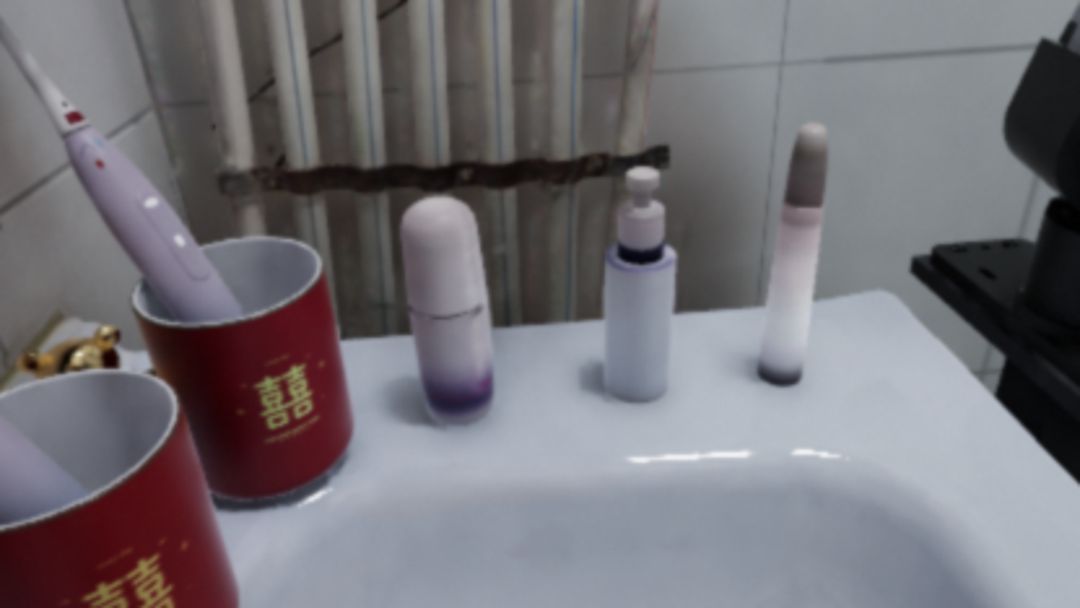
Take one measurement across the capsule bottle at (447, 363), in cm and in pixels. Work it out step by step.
Physical size ≈ 3.8 cm
Endpoints: (418, 367), (492, 357)
Apparent size = √((492 - 418)² + (367 - 357)²) = 75 px
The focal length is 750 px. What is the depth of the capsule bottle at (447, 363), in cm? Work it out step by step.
Depth = focal length · physical size / apparent size = 750 · 3.8 / 75 = 38.0 cm
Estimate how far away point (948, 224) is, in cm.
69.6
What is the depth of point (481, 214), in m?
0.65
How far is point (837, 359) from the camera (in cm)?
43.3
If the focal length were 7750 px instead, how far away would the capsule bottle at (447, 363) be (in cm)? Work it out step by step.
Depth = focal length · physical size / apparent size = 7750 · 3.8 / 75 = 392.7 cm
